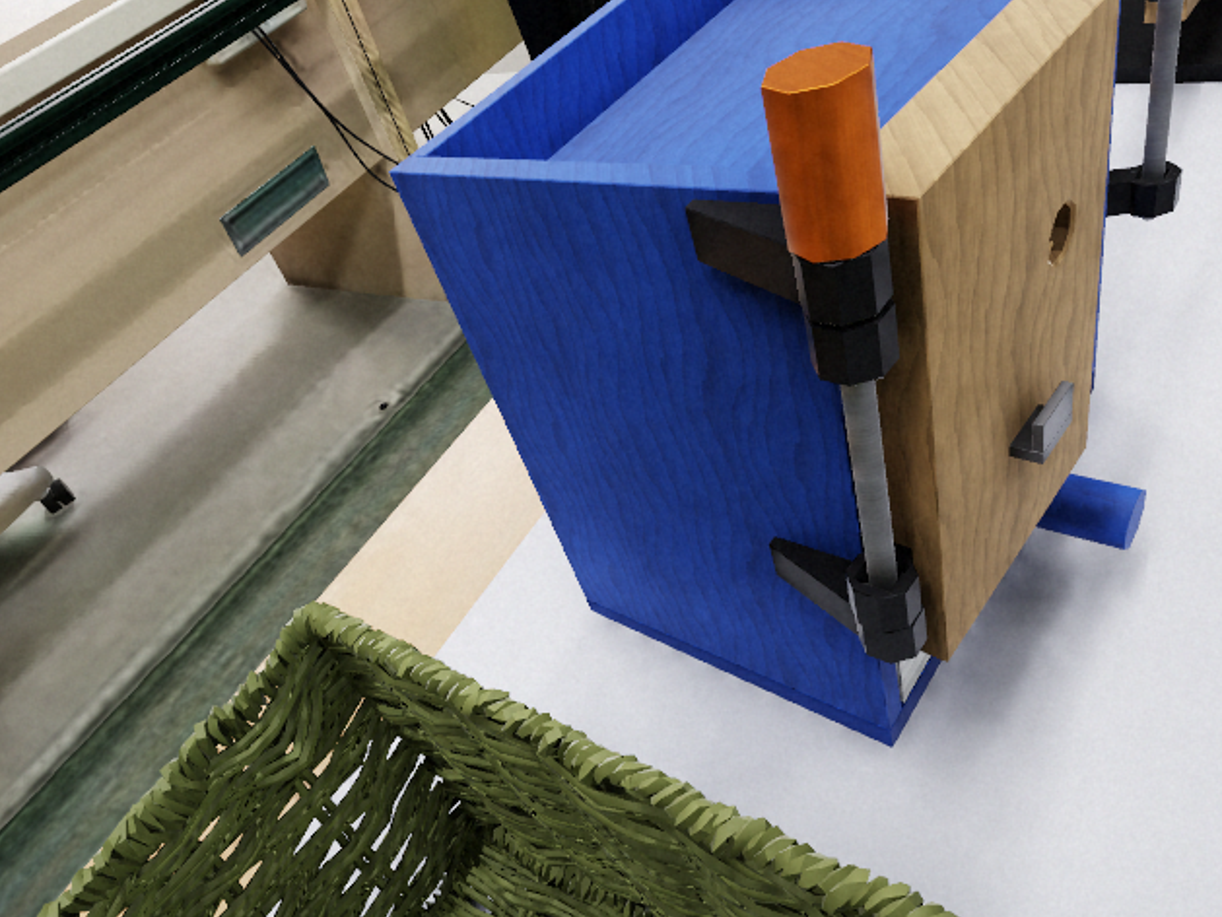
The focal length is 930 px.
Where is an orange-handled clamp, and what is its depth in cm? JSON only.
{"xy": [820, 148], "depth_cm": 13.4}
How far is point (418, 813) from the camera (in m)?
0.259
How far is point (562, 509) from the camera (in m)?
0.304
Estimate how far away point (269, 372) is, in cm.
189.3
